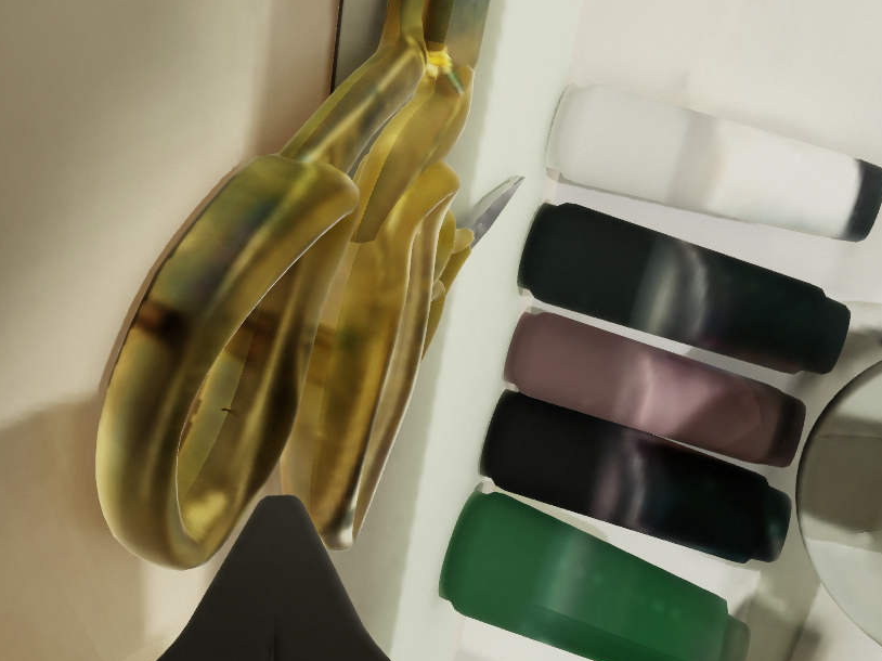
In the wrist camera view, aligning the jaws with the green thread cone at [491, 571] takes a move of 7.8 cm right and 21.3 cm down.
When the black thread cone at [628, 467] and the scissors at [348, 293] are compared by distance to the fingertips, the closer is the scissors.
The gap between the jaw tips and the mauve thread spool at [635, 398] is about 30.3 cm.
The white thread spool at [804, 177] is located 28.3 cm from the end effector's fingertips.
For the jaws to reach point [414, 148], they need to travel 2.4 cm right, 2.0 cm up and 7.8 cm forward.
The forward distance from the fingertips along the tool axis to the green thread cone at [491, 571] is 20.8 cm.
The arm's lateral step to align the jaws with point [579, 266] is 10.9 cm right.
